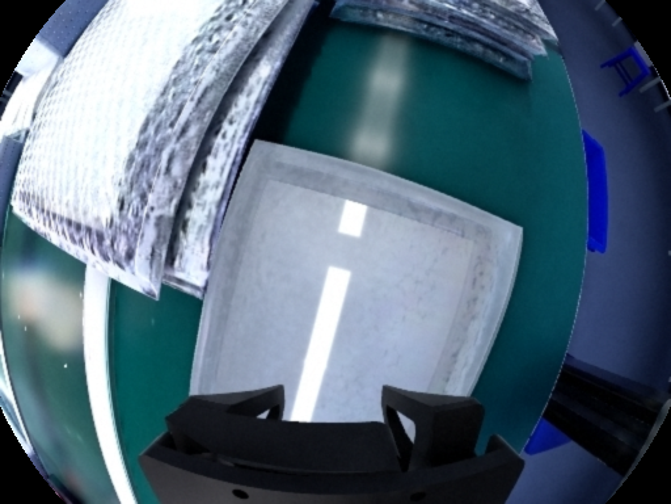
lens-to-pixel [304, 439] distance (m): 0.058
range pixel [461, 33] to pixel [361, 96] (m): 0.127
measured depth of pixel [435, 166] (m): 0.163
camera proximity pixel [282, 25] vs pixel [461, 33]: pixel [282, 25]
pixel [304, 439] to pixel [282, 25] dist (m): 0.188
